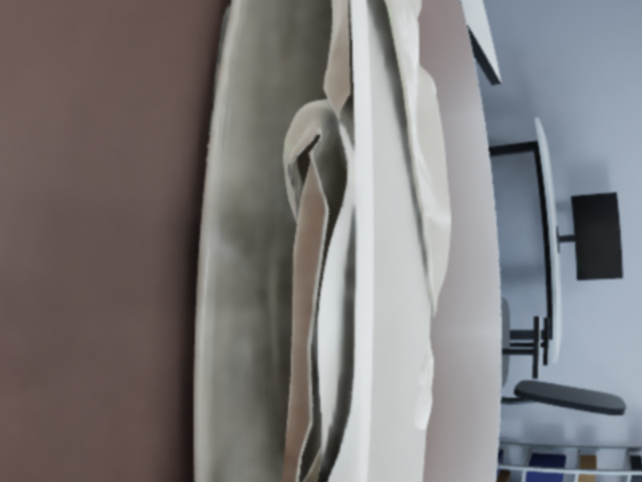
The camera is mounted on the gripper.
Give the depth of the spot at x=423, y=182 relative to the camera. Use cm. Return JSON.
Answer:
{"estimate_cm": 29.6}
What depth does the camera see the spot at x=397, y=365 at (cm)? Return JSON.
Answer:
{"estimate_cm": 24.2}
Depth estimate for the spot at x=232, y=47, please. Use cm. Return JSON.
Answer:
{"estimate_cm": 15.2}
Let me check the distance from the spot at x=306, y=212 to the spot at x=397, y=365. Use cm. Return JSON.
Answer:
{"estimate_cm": 15.8}
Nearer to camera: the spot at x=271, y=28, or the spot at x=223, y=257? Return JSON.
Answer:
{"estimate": "spot at x=223, y=257"}
